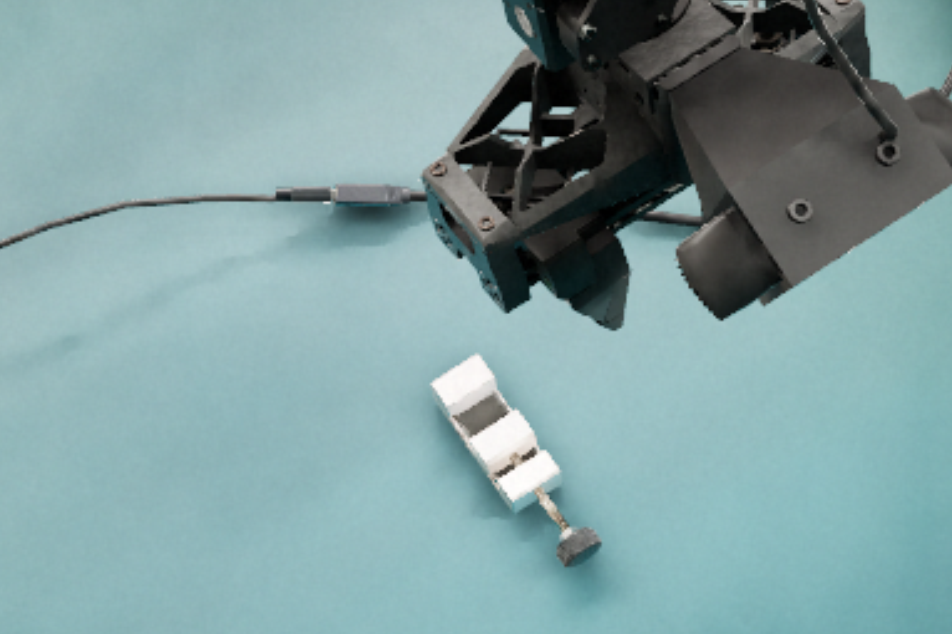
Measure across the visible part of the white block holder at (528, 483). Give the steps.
Physical size ≈ 10.3 cm
Opposite edges: (451, 370), (585, 561)
Apparent size = √((585 - 451)² + (561 - 370)²) = 233 px
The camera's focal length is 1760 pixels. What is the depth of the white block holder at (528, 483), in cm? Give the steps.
Distance = focal length × physical size / apparent size = 1760 × 10.3 / 233 = 77.8 cm
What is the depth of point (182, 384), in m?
0.81
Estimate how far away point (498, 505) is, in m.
0.77
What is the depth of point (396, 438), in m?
0.78
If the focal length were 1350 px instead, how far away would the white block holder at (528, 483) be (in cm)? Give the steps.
Distance = focal length × physical size / apparent size = 1350 × 10.3 / 233 = 59.7 cm
